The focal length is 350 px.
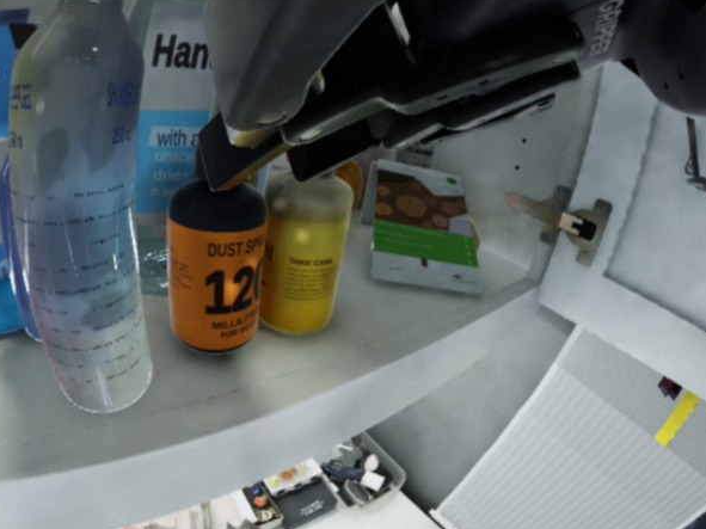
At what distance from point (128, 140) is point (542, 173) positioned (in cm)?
37.4

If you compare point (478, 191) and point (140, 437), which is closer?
point (140, 437)

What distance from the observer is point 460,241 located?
311 millimetres

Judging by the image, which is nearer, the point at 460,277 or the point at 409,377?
the point at 409,377

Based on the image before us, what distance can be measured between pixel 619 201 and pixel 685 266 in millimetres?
88

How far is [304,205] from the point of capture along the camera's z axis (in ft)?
0.516

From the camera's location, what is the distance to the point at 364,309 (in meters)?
0.231

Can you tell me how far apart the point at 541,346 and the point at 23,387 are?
48.8 cm

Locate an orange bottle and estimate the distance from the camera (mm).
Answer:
[200, 223], 128 mm

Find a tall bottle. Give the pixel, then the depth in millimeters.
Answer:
(83, 252), 83 millimeters

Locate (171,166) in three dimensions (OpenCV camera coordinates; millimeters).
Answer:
(-94, -49, 158)

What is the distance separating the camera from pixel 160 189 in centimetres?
16.1

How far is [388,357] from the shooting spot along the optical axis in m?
0.188

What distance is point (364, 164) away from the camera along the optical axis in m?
0.429

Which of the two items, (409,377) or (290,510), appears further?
(290,510)

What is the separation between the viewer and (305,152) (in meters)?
0.128

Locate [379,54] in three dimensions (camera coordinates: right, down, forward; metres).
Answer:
(0.005, -0.041, 0.059)

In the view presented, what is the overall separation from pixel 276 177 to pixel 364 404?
0.428ft

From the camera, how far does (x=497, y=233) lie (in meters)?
0.388
